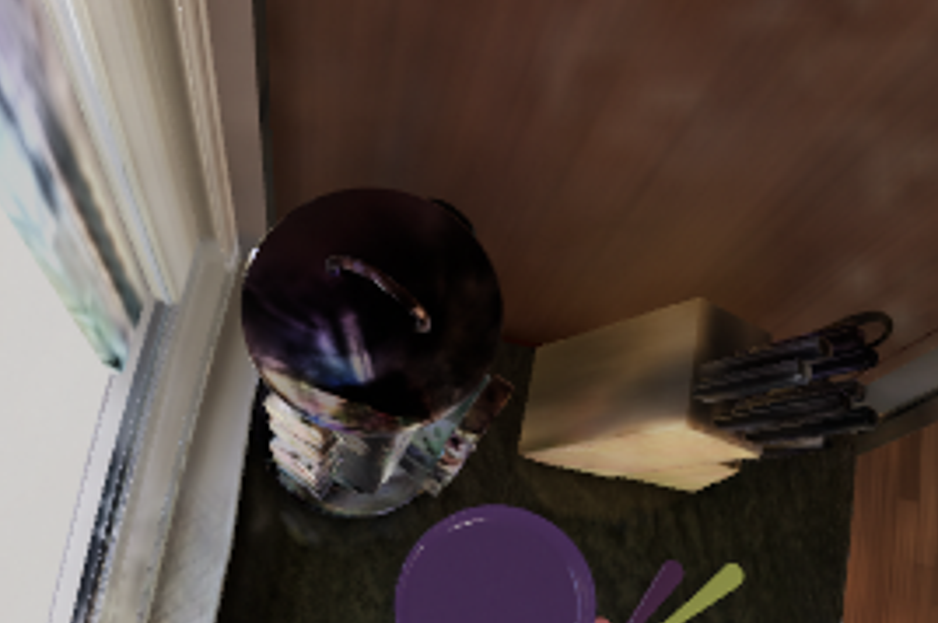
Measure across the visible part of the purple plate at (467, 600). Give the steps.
Physical size ≈ 18.5 cm
Edges: (395, 607), (595, 607)
Apparent size = 595 - 395 = 200 px
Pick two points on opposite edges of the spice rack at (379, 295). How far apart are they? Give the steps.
Physical size ≈ 15.3 cm
Edges: (241, 290), (464, 402)
Apparent size = √((464 - 241)² + (402 - 290)²) = 250 px
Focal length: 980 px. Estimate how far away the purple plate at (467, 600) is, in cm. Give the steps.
Distance from the camera = focal length · physical size / apparent size = 980 · 18.5 / 200 = 90.7 cm
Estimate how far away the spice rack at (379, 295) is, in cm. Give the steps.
Distance from the camera = focal length · physical size / apparent size = 980 · 15.3 / 250 = 60.0 cm
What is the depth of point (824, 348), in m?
0.65
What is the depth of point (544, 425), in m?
0.89
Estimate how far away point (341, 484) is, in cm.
88.4
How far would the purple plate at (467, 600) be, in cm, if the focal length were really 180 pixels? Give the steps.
Distance from the camera = focal length · physical size / apparent size = 180 · 18.5 / 200 = 16.6 cm
